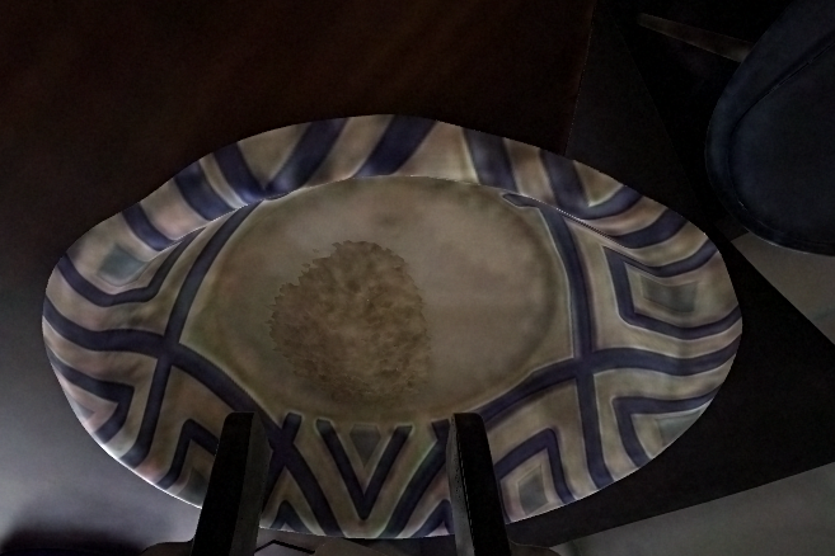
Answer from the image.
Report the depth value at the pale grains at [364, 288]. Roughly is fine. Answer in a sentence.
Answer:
The pale grains at [364, 288] sits 5 inches from the camera.
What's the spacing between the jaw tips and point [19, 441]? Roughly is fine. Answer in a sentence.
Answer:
The separation between the fingertips and point [19, 441] measures 6 inches.
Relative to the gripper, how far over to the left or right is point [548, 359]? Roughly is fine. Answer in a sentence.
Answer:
The left-right offset of point [548, 359] with respect to the end effector is 2 inches right.
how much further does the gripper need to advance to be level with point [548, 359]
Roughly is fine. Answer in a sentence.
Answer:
For the fingertips to be even with point [548, 359], the arm must advance 1 inch.
